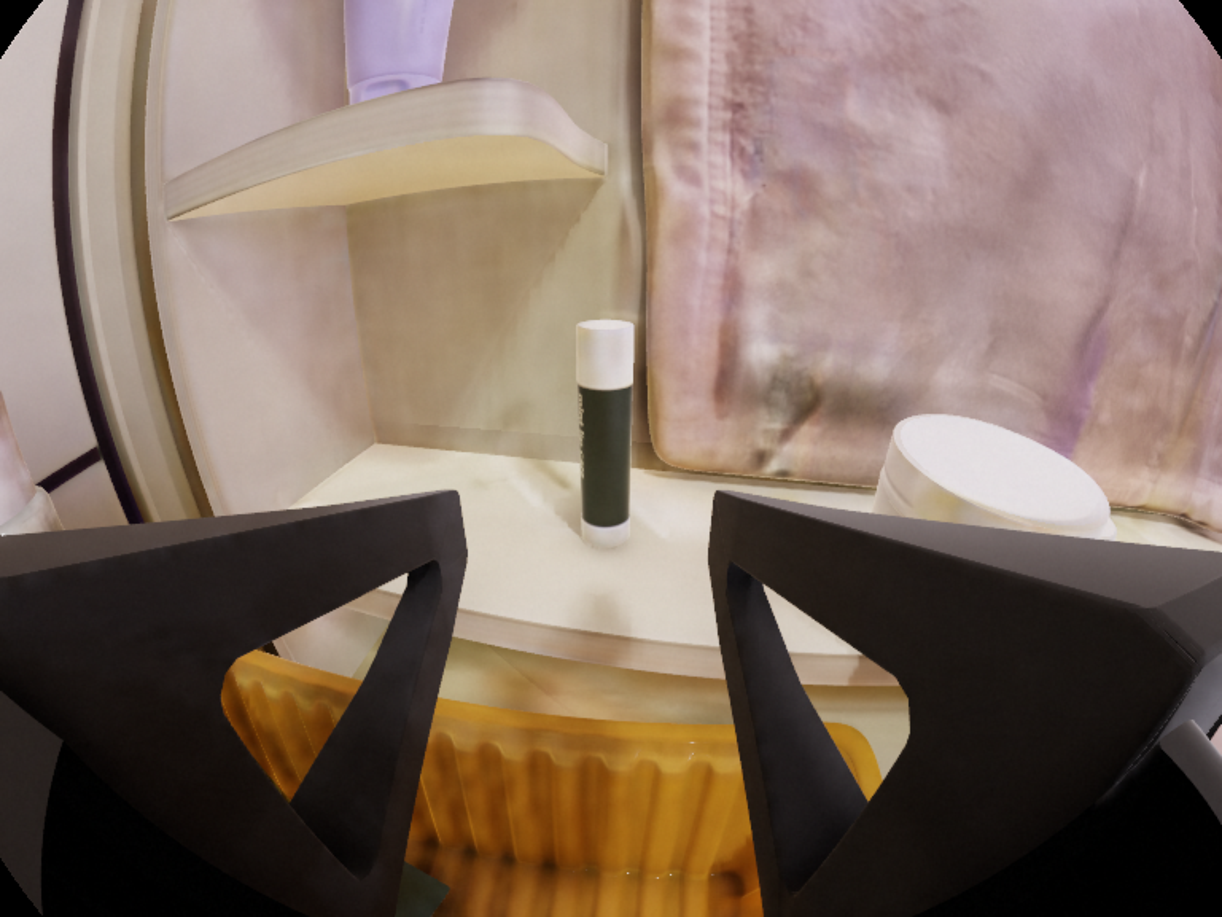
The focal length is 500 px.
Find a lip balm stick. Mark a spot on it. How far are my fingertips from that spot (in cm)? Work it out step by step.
Where the fingertips would meet: pixel (585, 525), depth ≈ 8.8 cm
Lip balm stick: pixel (614, 409), depth ≈ 13.7 cm
Forward = object depth - fingertip depth = 13.7 - 8.8 = 4.9 cm
Right of the fingertips ≈ 0.5 cm
Down from the fingertips ≈ -2.5 cm
Total distance = √(forward² + right² + down²) = √(4.9² + 0.5² + (-2.5)²) = 5.5 cm
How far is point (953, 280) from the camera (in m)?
0.137
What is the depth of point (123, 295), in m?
0.179
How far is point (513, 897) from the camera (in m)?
0.123
